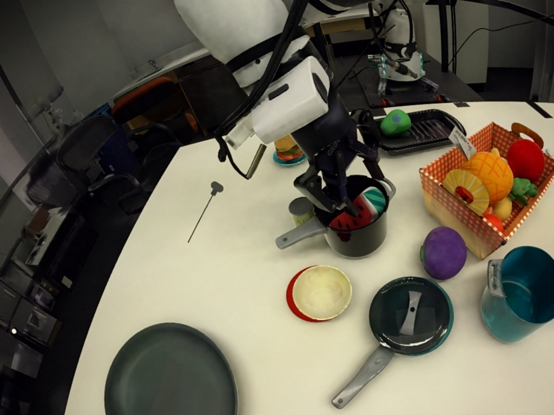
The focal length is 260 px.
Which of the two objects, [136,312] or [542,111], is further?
[542,111]

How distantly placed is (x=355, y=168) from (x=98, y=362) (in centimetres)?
68.7

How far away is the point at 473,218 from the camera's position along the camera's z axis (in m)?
0.29

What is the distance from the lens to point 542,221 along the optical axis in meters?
0.32

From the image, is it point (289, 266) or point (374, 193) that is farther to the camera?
point (289, 266)

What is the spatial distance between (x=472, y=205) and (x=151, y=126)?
171.7 cm

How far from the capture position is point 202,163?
0.76 meters

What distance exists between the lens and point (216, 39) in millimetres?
193

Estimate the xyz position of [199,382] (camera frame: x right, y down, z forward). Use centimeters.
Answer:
(-11.6, 26.2, 32.0)

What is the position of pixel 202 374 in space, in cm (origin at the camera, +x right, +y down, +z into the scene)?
(-11.3, 25.1, 32.9)

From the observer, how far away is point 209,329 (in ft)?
1.27

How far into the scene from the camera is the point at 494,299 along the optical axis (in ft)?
0.78

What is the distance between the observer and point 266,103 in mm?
213

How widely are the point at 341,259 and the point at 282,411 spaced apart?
0.25 meters

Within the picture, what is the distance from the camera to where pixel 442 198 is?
1.140 ft

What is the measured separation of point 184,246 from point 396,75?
87.5cm

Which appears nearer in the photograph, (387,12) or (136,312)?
(136,312)
